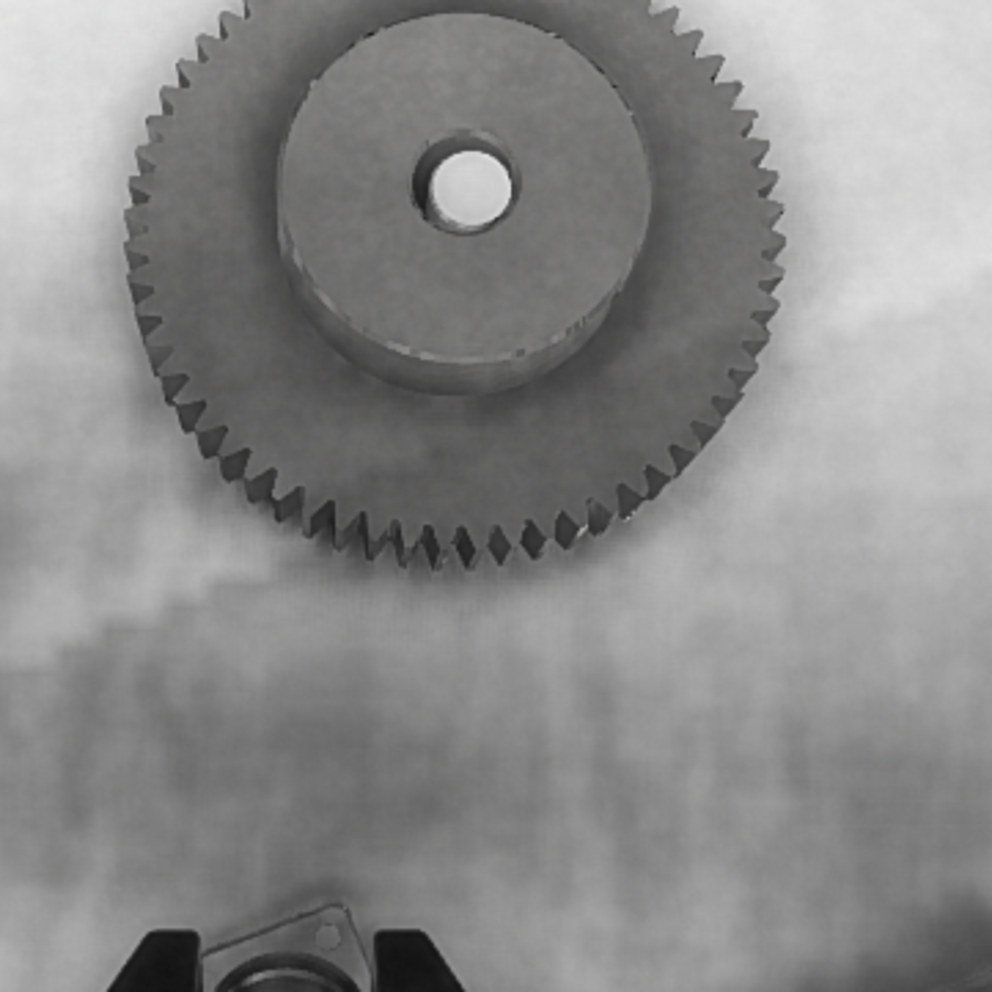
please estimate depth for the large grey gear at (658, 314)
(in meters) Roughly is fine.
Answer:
approximately 0.16 meters
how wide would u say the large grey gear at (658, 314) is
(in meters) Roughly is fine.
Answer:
approximately 0.06 meters
